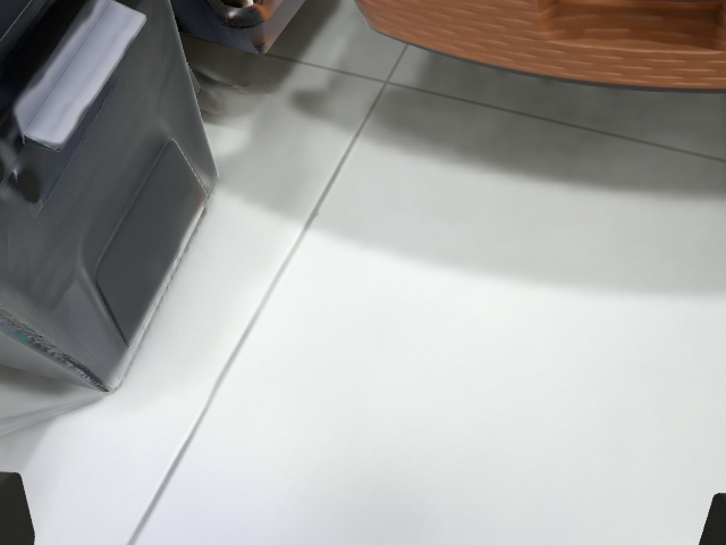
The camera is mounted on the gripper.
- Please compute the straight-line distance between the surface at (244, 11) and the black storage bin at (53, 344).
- 300 millimeters
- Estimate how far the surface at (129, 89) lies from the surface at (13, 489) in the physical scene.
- 432 millimeters
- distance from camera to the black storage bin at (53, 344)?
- 495 millimeters
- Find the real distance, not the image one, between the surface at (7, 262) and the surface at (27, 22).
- 128 millimeters
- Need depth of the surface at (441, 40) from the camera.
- 554 millimeters
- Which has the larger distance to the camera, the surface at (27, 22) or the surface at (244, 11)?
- the surface at (244, 11)
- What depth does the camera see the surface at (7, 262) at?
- 420 millimeters
